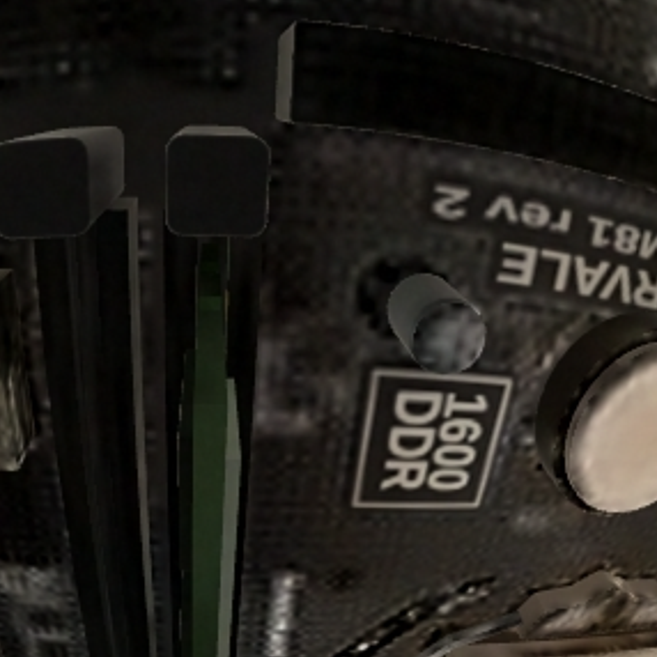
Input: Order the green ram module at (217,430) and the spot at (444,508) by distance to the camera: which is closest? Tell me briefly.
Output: The green ram module at (217,430), I think.
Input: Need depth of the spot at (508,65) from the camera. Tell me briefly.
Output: 1.6 inches or so.
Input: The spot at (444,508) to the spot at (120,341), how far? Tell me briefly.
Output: About 1.5 inches apart.
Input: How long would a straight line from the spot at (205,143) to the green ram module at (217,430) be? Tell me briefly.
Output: 0.6 inches or so.
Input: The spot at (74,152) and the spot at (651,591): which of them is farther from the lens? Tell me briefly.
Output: The spot at (651,591) is deeper.
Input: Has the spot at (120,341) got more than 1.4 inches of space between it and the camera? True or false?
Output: true
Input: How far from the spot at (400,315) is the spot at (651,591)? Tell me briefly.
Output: About 2.3 inches apart.
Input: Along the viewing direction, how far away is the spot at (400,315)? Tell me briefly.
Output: Close to 2.0 inches.
